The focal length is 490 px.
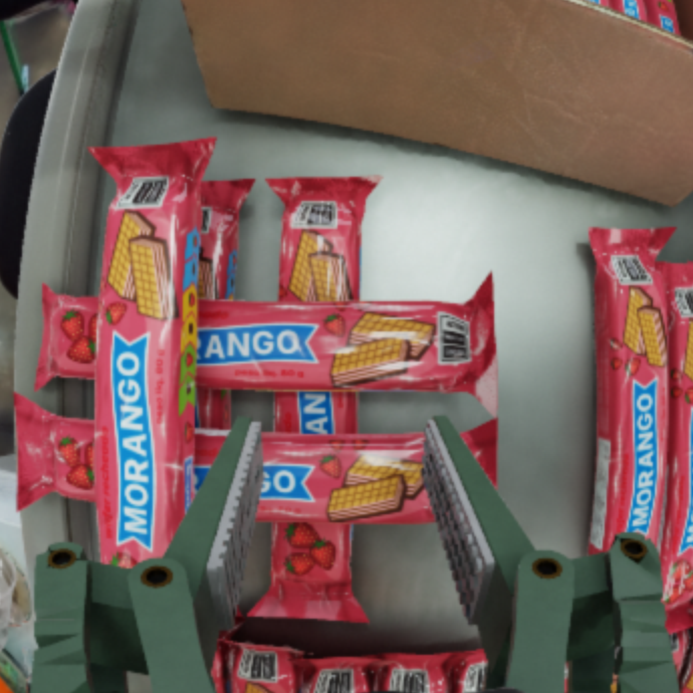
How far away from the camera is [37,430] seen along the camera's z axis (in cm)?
21.8

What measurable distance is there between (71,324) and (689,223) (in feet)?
1.232

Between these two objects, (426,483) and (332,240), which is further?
(332,240)

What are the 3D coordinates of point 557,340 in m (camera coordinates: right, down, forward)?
(0.121, 0.000, 0.263)

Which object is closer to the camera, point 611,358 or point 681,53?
point 681,53

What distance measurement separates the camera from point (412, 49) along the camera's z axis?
0.617 ft

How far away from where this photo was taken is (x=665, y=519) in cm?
23.7

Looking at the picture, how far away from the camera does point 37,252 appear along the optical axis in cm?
24.4

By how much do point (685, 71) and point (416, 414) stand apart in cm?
22.0

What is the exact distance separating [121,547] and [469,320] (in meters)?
0.184

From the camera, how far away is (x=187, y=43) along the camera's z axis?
0.269 metres

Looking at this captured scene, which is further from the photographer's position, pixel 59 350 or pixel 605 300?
pixel 605 300

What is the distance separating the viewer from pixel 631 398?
0.234 m

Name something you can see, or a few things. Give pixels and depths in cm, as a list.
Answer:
- pink packet (643,320): 23.4 cm

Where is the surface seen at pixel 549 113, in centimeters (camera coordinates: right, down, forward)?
(10.4, -11.3, 20.8)

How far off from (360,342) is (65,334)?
14.3 cm

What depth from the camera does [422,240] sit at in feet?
0.868

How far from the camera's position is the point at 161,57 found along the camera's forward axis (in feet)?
0.882
